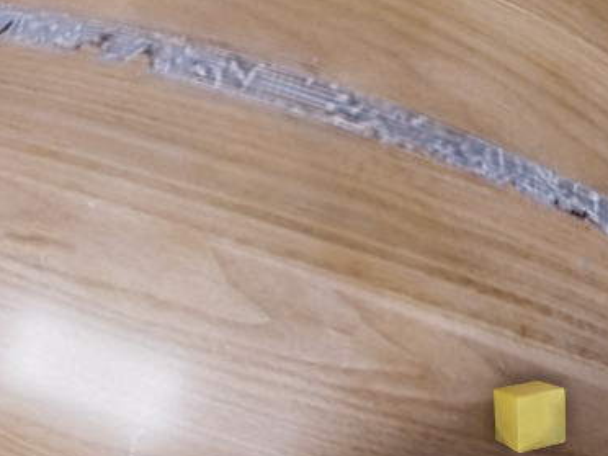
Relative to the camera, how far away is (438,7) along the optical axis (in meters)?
0.252

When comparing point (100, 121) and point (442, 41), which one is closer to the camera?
point (100, 121)

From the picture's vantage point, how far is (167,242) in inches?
8.76

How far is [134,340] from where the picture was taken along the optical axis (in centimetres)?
21.5

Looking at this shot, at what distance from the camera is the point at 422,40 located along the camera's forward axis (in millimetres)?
248

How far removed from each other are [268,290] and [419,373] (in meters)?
0.076

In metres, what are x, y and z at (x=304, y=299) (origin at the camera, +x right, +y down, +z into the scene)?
(0.000, 0.031, 0.224)

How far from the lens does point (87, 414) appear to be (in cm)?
20.8

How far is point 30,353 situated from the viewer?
21.0cm

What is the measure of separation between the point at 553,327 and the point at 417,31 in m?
0.158

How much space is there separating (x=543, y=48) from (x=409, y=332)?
16.8 centimetres

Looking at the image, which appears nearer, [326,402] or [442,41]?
[326,402]

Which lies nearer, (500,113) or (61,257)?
(61,257)

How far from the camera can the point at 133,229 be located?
222 mm

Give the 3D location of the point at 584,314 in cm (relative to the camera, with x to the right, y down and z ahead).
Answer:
(14.1, 3.9, 23.6)

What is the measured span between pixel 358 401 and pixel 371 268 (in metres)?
0.058

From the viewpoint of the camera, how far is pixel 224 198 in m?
0.227

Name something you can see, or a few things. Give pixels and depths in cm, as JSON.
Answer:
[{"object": "yellow block", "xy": [545, 417], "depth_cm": 20.1}]
